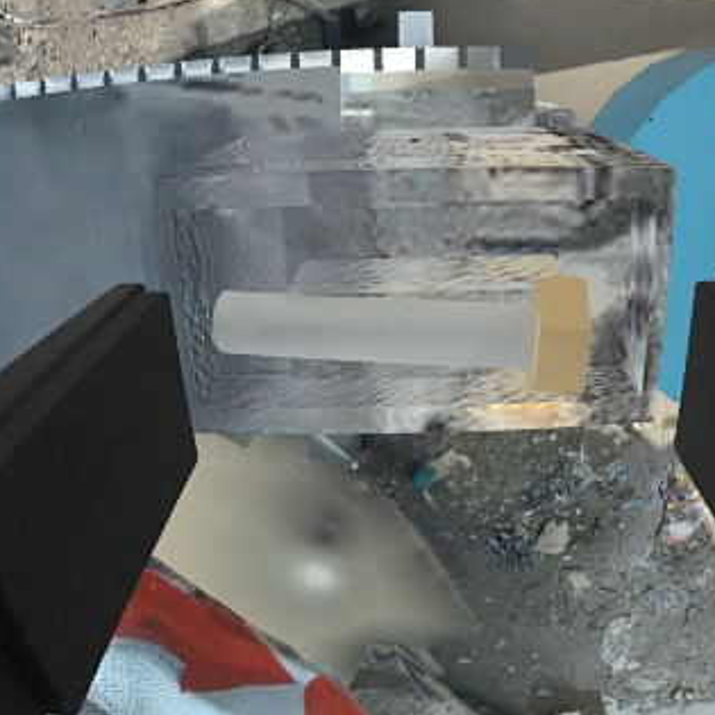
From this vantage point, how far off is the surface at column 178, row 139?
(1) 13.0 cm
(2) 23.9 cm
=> (1)
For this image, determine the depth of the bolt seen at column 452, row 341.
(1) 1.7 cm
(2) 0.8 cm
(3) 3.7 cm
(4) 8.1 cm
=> (4)
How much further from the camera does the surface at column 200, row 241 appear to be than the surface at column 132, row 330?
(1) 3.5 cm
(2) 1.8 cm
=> (1)
